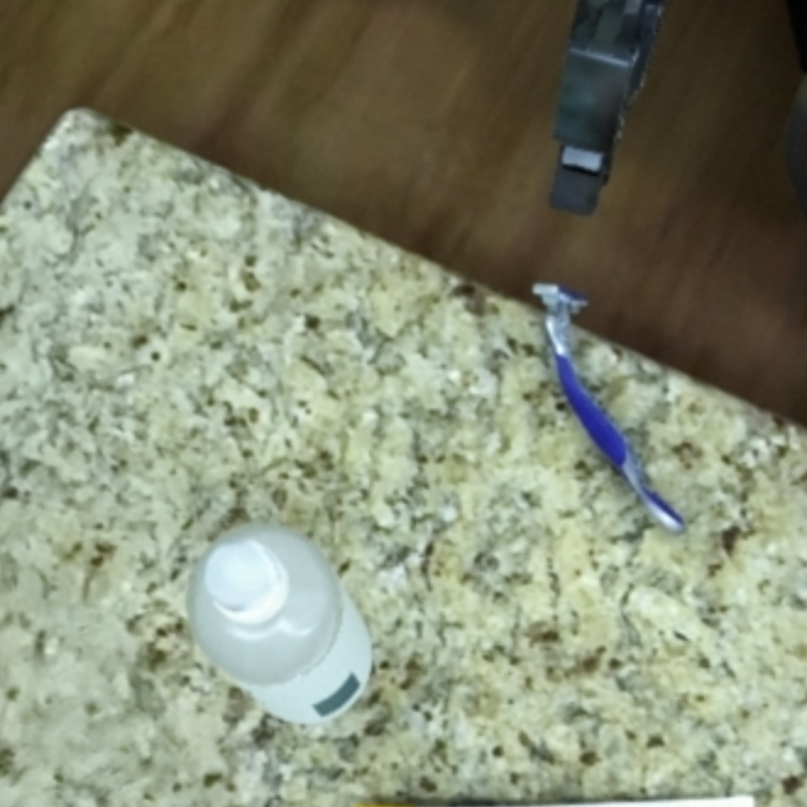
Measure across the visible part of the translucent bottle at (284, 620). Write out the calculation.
Real size ≈ 5.3 cm
Opposite edges: (228, 677), (334, 571)
Size in pixels = √((334 − 228)² + (677 − 571)²) = 150 px
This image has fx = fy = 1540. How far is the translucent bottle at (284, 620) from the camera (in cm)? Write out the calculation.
Distance from the camera = focal length × real size / size in pixels = 1540 × 5.3 / 150 = 54.4 cm
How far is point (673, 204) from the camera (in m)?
1.650
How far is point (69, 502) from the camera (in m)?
0.713
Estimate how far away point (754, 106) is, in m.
1.689
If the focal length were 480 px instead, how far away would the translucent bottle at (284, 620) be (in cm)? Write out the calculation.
Distance from the camera = focal length × real size / size in pixels = 480 × 5.3 / 150 = 17.0 cm
